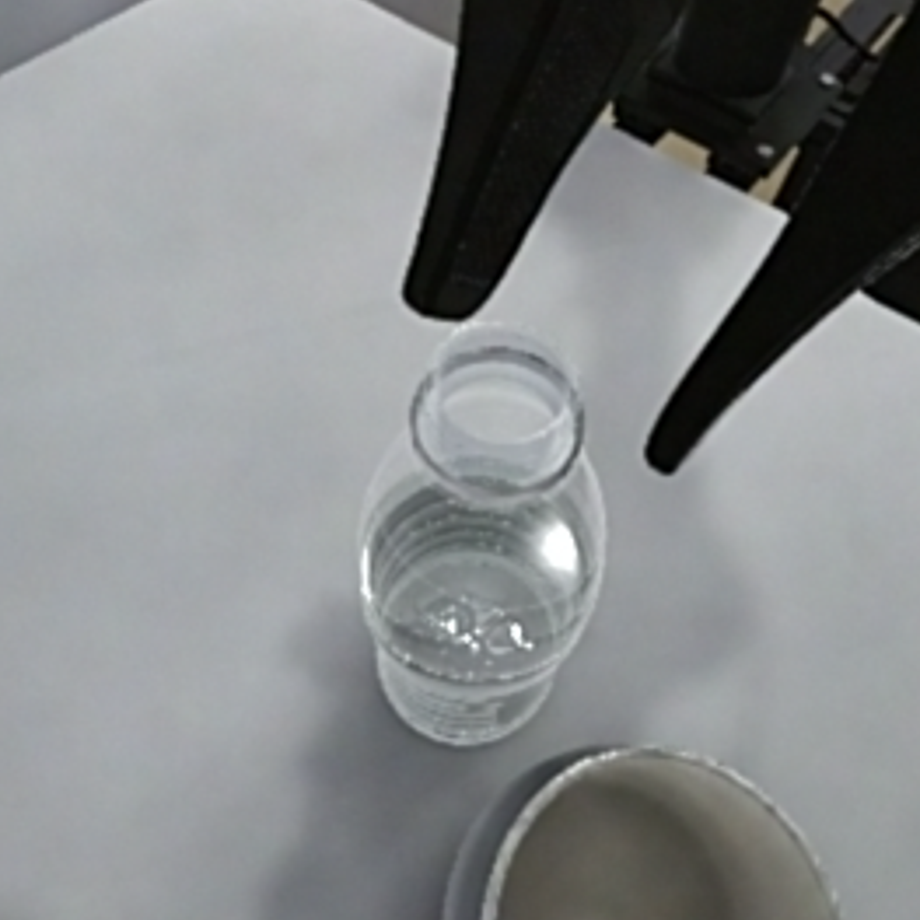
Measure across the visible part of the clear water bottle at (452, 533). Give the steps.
Physical size ~ 5.2 cm
Edge pixels: (357, 533), (604, 533)
Size in pixels = 604 - 357 = 247 px
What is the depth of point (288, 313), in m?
0.348
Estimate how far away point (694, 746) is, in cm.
26.2
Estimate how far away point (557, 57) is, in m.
0.116
